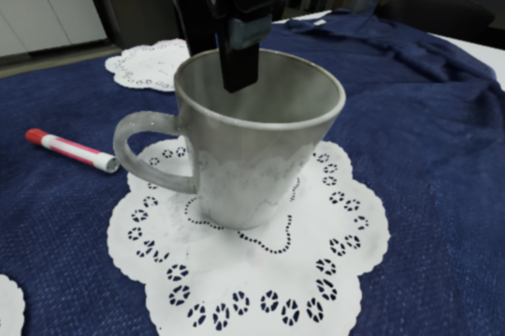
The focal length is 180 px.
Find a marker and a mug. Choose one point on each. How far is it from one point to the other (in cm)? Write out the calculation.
Marker: pixel (64, 145), depth ≈ 20.0 cm
Mug: pixel (229, 142), depth ≈ 8.0 cm
Difference across the image ≈ 18.1 cm
Depth difference = 20.0 - 8.0 = 12.0 cm
Distance = sqrt(difference across the image^2 + depth difference^2) = sqrt(18.1^2 + 12.0^2) = 21.7 cm
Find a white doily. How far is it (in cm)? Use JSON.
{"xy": [6, 291], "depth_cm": 12.9}
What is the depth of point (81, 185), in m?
0.188
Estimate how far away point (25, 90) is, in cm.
29.9
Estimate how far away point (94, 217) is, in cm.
16.8
